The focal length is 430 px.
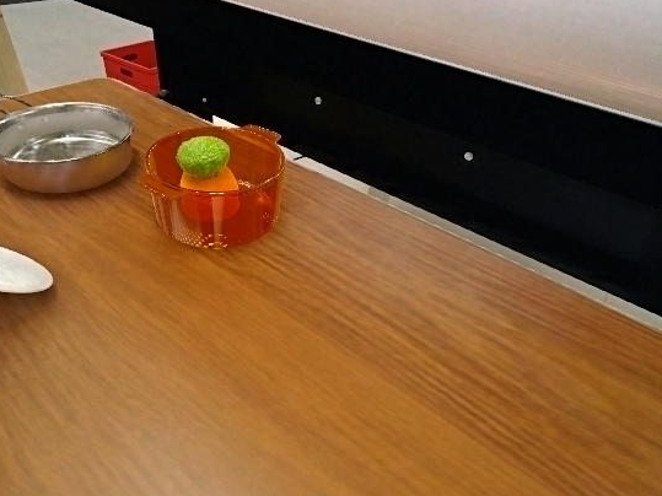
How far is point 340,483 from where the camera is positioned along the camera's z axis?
0.160m

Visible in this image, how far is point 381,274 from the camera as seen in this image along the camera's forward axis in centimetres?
25.3

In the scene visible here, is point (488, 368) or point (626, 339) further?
point (626, 339)

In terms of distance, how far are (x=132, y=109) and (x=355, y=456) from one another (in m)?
0.357

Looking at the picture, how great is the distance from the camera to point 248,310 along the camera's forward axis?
21.8cm

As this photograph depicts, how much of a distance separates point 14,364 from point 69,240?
8.6 centimetres

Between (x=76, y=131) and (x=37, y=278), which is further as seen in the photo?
(x=76, y=131)

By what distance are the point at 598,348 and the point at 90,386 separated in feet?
0.801

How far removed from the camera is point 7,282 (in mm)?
180

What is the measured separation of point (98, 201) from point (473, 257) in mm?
244

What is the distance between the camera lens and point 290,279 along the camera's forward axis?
23.9 cm

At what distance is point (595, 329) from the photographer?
24.3cm

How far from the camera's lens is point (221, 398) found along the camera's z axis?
178 millimetres

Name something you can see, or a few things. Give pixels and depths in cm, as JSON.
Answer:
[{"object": "silver pan", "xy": [75, 151], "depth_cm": 31.3}, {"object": "white utensil", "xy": [7, 275], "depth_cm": 18.4}]

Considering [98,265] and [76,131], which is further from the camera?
[76,131]

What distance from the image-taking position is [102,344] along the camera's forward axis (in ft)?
0.619

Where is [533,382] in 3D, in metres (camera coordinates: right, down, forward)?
(0.093, 0.062, 0.210)

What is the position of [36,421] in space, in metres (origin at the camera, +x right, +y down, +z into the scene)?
(-0.116, 0.068, 0.157)
